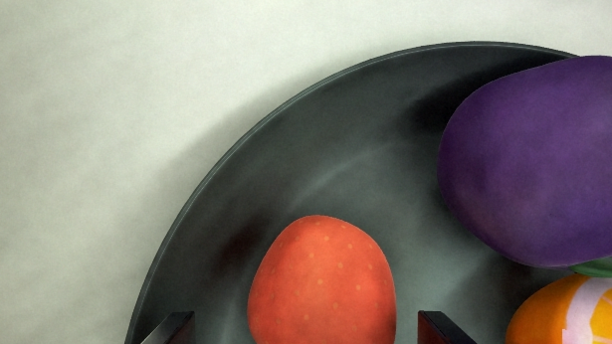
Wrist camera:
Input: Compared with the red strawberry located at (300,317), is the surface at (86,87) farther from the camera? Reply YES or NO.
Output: YES
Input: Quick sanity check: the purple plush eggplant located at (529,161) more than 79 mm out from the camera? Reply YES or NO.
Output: YES
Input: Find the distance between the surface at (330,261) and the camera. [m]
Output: 0.123 m.
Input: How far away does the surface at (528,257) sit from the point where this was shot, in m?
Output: 0.132 m from the camera.
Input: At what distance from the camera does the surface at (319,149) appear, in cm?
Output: Somewhere near 16.8 cm.
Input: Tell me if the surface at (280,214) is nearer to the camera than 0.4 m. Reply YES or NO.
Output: YES
